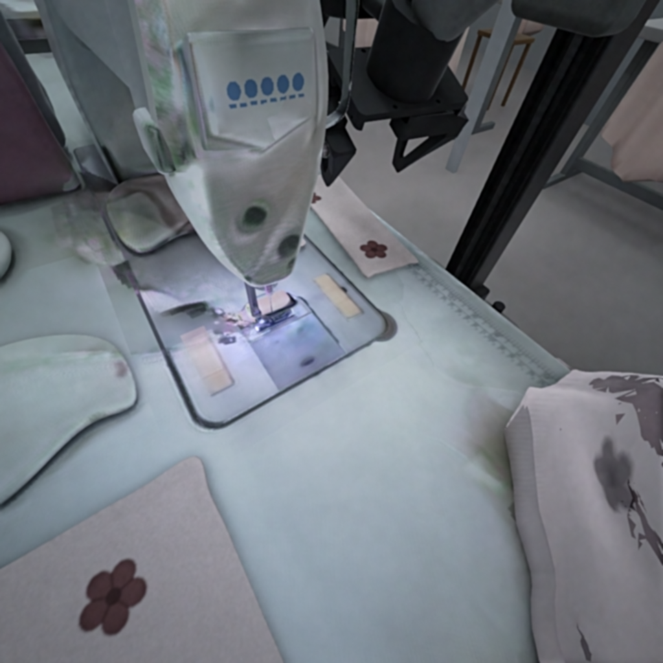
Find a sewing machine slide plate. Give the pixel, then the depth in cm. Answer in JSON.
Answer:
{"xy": [308, 349], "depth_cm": 26.6}

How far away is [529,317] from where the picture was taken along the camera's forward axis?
136.9cm

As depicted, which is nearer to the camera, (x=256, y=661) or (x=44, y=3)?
(x=256, y=661)

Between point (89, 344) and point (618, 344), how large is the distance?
174.4cm

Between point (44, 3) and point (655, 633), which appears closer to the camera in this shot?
point (655, 633)

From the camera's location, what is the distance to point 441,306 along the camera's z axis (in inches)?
12.06

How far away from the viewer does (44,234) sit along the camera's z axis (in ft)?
1.091

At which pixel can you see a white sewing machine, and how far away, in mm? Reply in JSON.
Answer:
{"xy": [253, 175], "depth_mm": 151}

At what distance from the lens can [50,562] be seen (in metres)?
0.171

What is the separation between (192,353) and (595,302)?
1793 mm

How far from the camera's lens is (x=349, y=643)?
0.161 meters

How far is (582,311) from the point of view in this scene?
1.413 metres

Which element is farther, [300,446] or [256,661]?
[300,446]

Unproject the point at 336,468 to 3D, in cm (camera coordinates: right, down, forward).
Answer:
(0.3, 9.2, 21.2)

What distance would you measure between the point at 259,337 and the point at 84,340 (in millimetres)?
137

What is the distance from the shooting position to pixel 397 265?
0.333 metres

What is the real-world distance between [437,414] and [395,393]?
3.4 cm

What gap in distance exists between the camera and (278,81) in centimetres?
12.8

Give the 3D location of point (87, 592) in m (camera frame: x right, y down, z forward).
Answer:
(-0.127, 0.136, 0.165)
